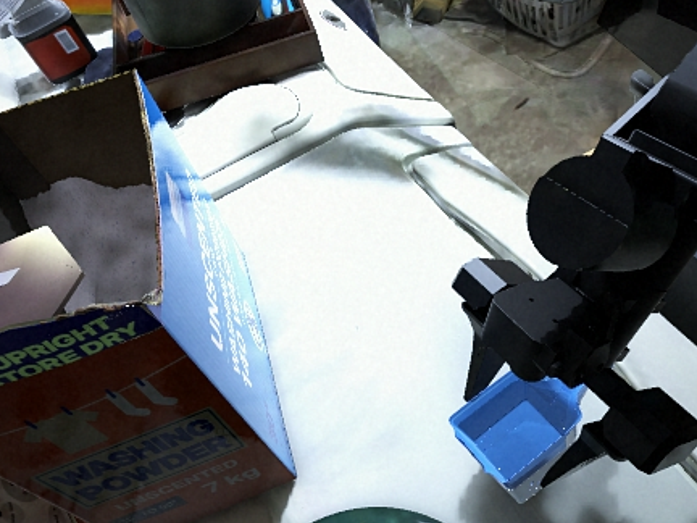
Guess how far the detergent box near x=133, y=315 is from the lens. In mm, please. Digits only.
357

Quick one: the blue measuring cup near x=483, y=425 or the clear bottle near x=45, y=29, which is farther out from the camera?
clear bottle

Could you work out the distance between point x=0, y=372 and the blue measuring cup near x=483, y=425? In mm, please. Digits only.
321

Along the viewing direction, how far away is point x=310, y=320? In mm, please. Digits only.
656

